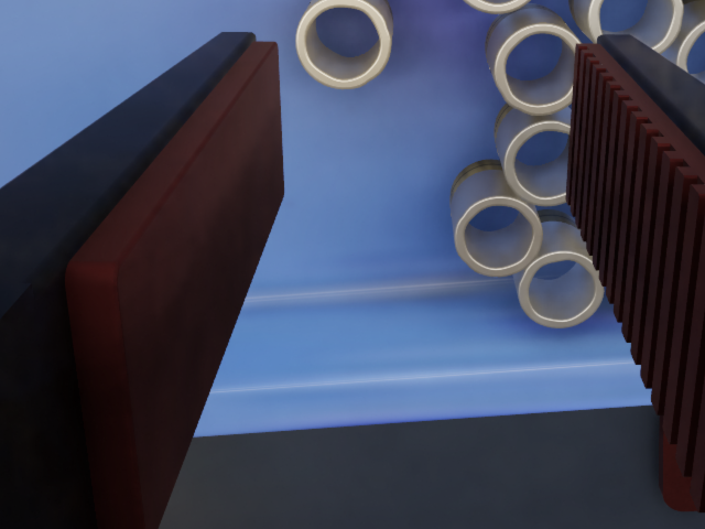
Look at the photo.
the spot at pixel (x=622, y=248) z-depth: 9.0 cm
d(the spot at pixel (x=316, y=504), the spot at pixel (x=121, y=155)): 119.5 cm
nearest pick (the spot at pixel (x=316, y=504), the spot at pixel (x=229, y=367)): the spot at pixel (x=229, y=367)
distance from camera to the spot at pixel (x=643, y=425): 115.4 cm
